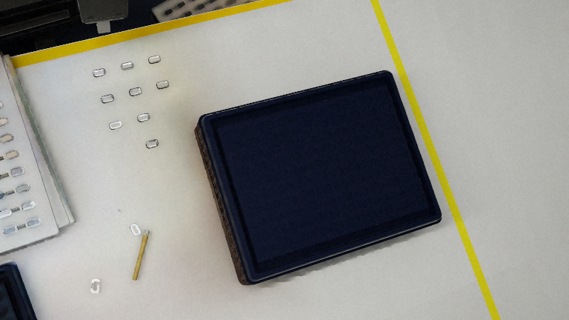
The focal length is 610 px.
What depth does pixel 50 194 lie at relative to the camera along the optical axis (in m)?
0.70

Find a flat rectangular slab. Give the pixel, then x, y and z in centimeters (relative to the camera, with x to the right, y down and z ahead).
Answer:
(29,121), at (-29.9, -4.5, 71.3)

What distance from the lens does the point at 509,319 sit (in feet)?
2.67

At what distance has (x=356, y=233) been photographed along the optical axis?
0.73 meters

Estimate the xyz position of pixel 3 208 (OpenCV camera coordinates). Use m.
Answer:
(-0.314, 0.054, 0.682)

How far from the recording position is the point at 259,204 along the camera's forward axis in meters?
0.70

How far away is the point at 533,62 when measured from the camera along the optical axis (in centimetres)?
91.0

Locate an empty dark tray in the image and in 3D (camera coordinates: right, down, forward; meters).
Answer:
(305, 194), at (0.025, 0.041, 0.720)

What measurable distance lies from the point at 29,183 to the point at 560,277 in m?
0.70

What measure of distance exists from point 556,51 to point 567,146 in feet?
0.48

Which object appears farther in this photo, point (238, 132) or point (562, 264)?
point (562, 264)

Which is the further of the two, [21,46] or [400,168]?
[21,46]

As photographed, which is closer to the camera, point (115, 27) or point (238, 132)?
point (238, 132)

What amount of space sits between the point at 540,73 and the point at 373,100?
31.1 cm

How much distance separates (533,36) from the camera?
920 millimetres

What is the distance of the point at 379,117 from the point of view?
76.1cm

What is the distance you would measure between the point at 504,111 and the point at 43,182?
62.8 centimetres

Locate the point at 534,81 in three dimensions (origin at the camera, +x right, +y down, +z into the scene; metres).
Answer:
(0.371, -0.117, 0.904)

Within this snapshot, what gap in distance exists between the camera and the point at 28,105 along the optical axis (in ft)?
2.37
